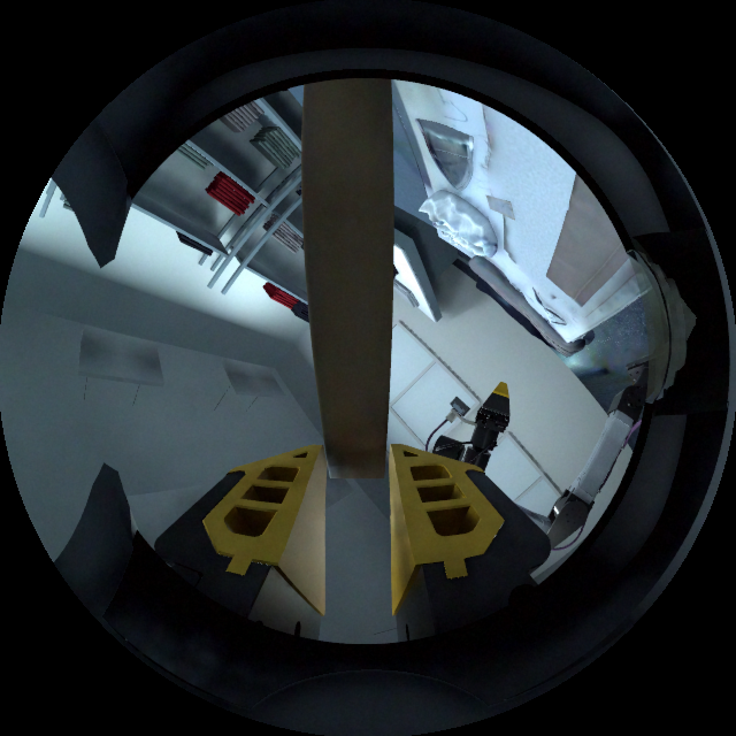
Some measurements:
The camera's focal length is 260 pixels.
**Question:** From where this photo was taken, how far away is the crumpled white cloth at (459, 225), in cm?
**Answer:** Around 59 centimetres

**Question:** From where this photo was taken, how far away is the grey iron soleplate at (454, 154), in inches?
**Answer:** Around 16 inches

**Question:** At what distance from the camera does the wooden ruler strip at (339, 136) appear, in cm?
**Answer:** Around 5 centimetres

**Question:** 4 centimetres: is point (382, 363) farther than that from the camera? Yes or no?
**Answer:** Yes

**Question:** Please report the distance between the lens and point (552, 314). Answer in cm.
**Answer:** Around 63 centimetres

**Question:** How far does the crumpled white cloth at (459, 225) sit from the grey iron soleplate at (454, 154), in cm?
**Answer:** Around 21 centimetres

